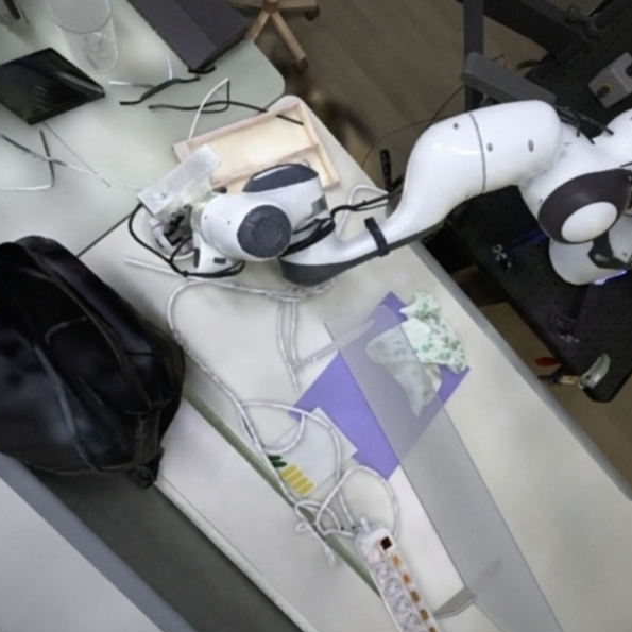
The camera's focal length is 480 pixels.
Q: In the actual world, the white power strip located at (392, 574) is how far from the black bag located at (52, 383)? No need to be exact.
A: Somewhere around 31 inches.
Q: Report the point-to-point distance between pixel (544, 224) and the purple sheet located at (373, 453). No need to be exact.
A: ~22 inches
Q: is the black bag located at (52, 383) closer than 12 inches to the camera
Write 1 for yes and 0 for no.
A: 0
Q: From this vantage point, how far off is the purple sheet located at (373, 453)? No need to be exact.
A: The camera is 39 inches from the purple sheet located at (373, 453).
